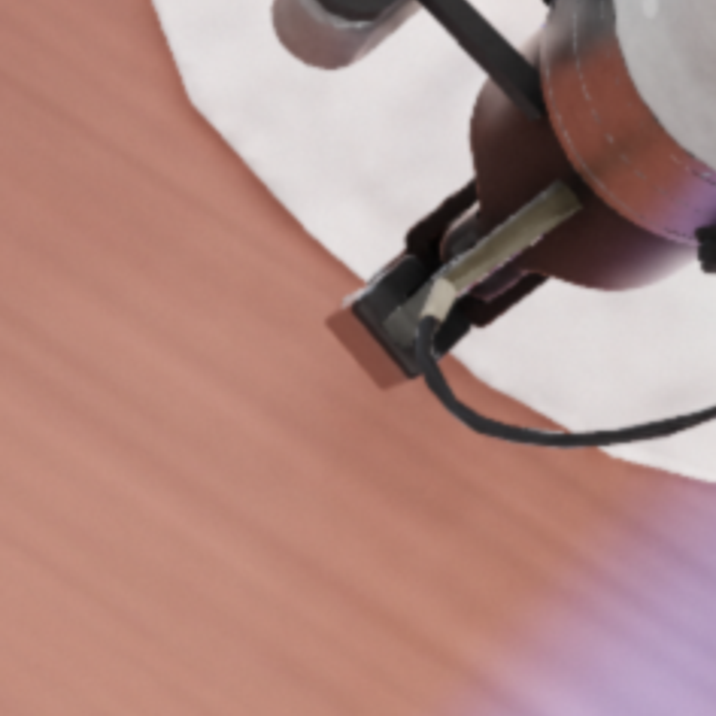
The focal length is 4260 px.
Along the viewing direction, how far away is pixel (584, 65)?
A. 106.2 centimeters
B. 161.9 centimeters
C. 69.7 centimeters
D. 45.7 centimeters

A

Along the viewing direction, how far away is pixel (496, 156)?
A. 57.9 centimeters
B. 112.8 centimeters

B

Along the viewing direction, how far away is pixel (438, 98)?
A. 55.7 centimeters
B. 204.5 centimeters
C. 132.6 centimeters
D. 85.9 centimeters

C

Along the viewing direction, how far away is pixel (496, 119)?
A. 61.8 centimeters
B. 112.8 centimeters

B

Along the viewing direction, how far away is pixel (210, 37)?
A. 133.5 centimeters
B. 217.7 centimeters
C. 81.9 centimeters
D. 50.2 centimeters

A

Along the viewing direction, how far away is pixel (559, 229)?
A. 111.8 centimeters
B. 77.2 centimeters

A

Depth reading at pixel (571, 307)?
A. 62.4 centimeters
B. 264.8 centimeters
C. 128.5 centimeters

C

